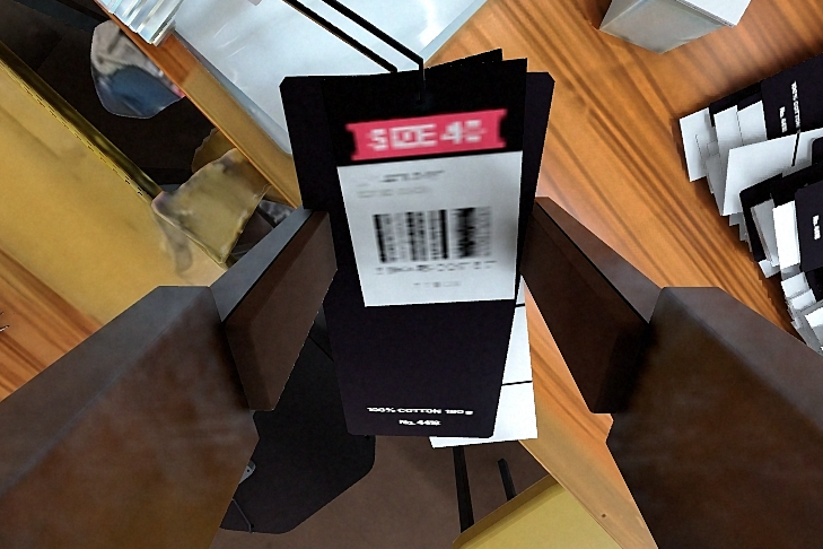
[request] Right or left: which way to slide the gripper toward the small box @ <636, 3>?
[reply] It's right for the small box @ <636, 3>.
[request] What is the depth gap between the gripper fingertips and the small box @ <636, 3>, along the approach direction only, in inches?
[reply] About 5 inches along the axis.
